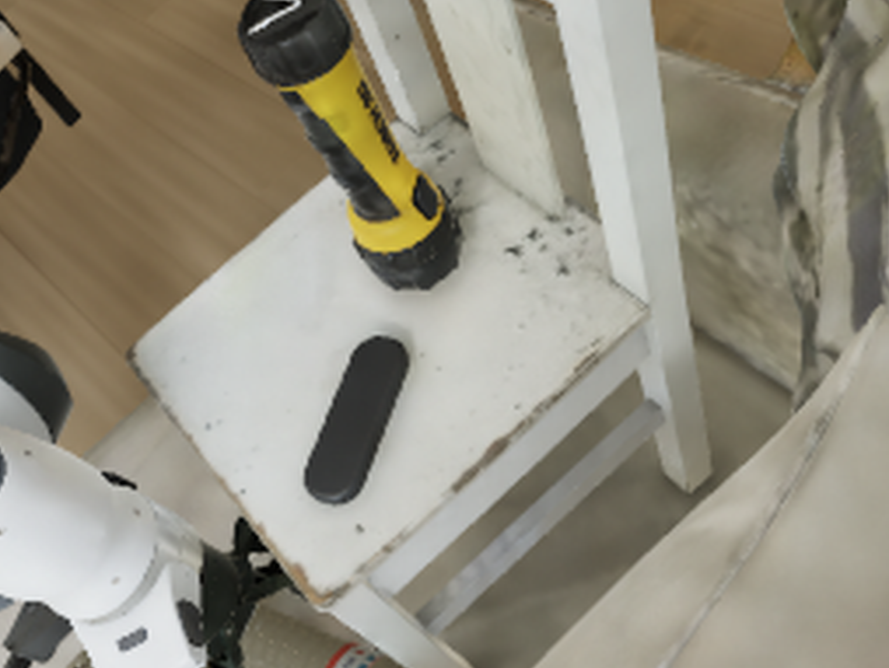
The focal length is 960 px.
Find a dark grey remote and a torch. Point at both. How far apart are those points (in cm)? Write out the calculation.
Dark grey remote: at (369, 365), depth ≈ 59.8 cm
Torch: at (421, 222), depth ≈ 58.1 cm
Difference in the image plane ≈ 9.2 cm
Depth difference = 59.8 − 58.1 = 1.7 cm
Distance = √(difference in the image plane² + depth difference²) = √(9.2² + 1.7²) = 9.4 cm
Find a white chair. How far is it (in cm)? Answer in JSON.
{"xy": [484, 421], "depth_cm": 56.9}
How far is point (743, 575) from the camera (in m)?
0.387
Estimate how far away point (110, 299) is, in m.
1.790
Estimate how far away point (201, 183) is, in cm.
187.5
